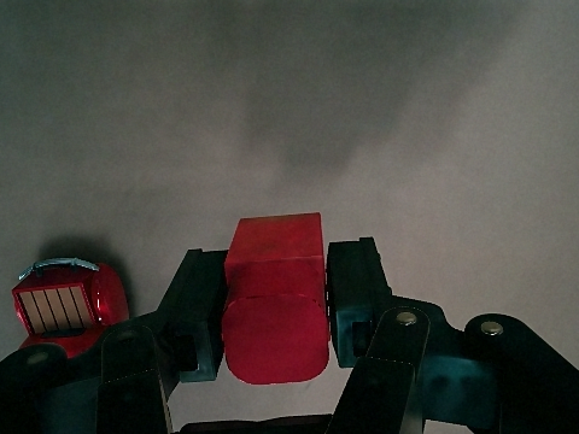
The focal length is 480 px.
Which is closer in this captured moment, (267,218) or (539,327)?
(267,218)

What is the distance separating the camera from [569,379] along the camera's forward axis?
0.09m

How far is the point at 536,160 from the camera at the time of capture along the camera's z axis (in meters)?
0.23

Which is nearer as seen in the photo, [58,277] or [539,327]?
[58,277]

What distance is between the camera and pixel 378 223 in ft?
0.80

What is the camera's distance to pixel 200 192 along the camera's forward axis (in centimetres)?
24.1

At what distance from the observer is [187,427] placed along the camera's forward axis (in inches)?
3.63

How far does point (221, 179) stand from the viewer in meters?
0.24

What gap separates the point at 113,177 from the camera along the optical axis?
240mm

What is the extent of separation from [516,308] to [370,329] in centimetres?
16.4

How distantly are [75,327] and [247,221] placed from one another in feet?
0.40

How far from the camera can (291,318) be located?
131 mm

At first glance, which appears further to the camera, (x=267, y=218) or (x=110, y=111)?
(x=110, y=111)

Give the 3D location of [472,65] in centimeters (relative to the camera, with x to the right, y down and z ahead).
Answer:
(8.2, -6.8, 21.2)

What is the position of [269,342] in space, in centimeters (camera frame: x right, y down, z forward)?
(-0.5, 3.5, 13.4)

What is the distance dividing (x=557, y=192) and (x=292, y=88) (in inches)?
5.53

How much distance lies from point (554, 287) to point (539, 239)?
3.1 cm
